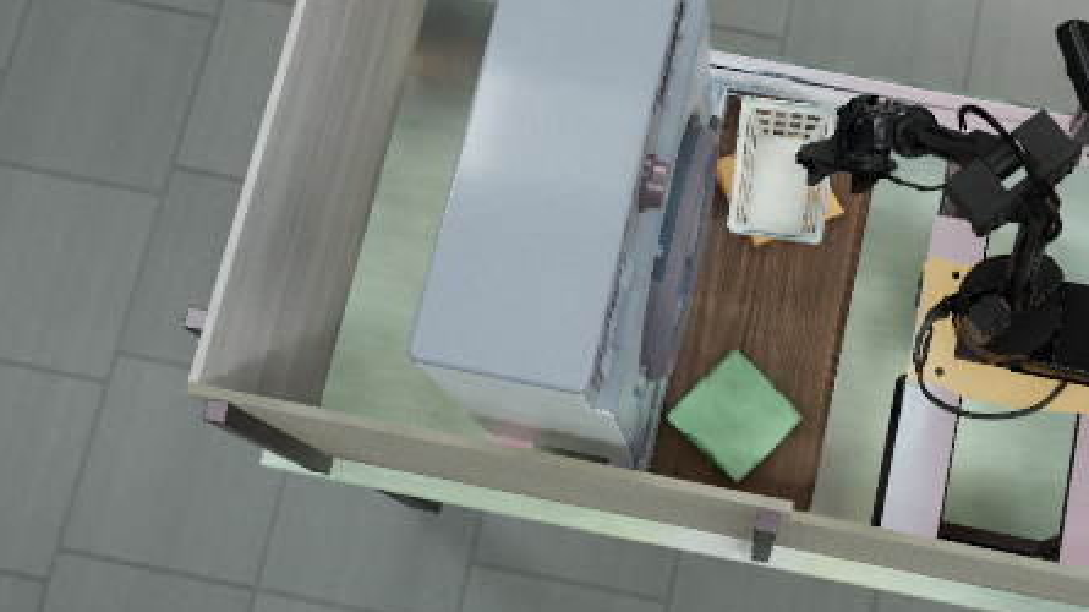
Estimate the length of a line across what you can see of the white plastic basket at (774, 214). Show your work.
Real size: about 14.4 cm
Opposite edges: (774, 237), (790, 103)
Size in the image = sqrt((790 - 774)^2 + (237 - 103)^2) = 135 px
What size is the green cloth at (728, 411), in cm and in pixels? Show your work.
Real size: about 10.2 cm
Opposite edges: (700, 383), (769, 452)
Size in the image = sqrt((769 - 700)^2 + (452 - 383)^2) = 98 px
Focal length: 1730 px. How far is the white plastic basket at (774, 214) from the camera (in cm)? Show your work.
Depth = focal length * real size / size in the image = 1730 * 14.4 / 135 = 184.5 cm
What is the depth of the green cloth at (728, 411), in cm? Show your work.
Depth = focal length * real size / size in the image = 1730 * 10.2 / 98 = 180.1 cm
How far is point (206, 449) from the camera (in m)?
2.643
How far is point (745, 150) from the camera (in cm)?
188.0
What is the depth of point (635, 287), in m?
1.448
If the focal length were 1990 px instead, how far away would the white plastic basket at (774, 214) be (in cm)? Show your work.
Depth = focal length * real size / size in the image = 1990 * 14.4 / 135 = 212.3 cm
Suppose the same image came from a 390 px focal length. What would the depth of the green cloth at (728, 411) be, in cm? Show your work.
Depth = focal length * real size / size in the image = 390 * 10.2 / 98 = 40.6 cm
